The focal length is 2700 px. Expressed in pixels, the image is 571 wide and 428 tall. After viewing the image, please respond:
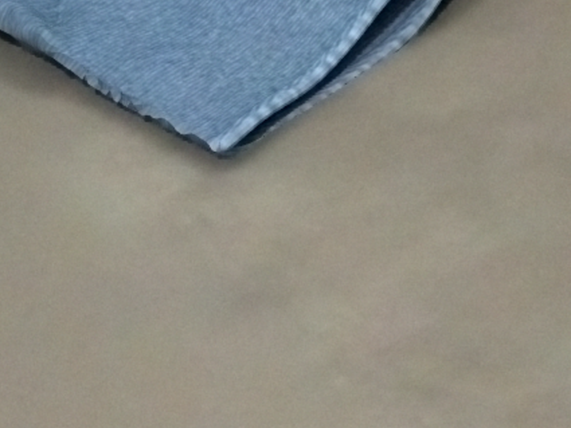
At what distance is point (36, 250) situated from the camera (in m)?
0.814

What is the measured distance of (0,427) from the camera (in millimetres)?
748

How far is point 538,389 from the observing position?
0.724 meters

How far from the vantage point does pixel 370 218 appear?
0.800 metres

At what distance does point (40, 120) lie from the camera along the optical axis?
2.865 ft

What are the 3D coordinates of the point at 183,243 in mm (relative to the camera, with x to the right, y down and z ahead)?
(-30, 9, 805)

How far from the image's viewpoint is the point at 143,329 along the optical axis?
774mm

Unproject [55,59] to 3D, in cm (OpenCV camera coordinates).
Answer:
(-7.5, -5.1, 88.5)

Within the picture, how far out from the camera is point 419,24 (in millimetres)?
876

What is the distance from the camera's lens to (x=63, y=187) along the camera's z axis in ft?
2.755

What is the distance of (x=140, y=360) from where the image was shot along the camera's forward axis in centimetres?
76.2
